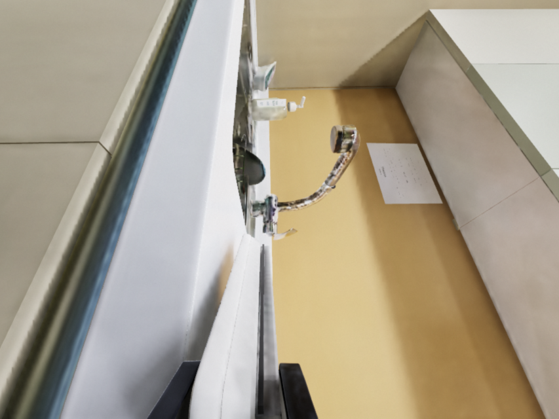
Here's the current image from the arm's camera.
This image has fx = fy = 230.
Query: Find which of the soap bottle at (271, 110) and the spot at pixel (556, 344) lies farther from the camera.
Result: The soap bottle at (271, 110)
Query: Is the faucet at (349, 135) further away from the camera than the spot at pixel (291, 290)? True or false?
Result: False
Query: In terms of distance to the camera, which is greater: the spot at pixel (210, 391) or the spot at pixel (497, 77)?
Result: The spot at pixel (497, 77)
